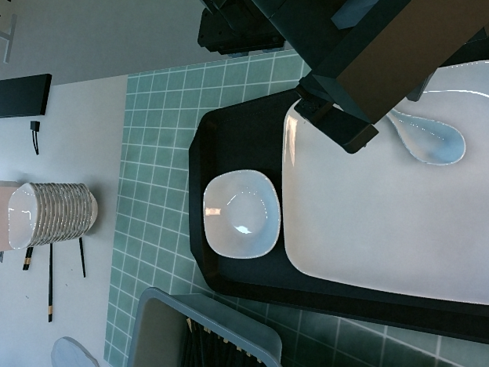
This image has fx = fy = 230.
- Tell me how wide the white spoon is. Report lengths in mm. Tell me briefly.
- Probably around 44 mm.
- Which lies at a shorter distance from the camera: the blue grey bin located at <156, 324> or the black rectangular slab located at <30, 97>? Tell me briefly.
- Pretty sure it's the blue grey bin.
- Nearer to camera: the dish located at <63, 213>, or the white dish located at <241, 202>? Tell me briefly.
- The white dish is nearer the lens.
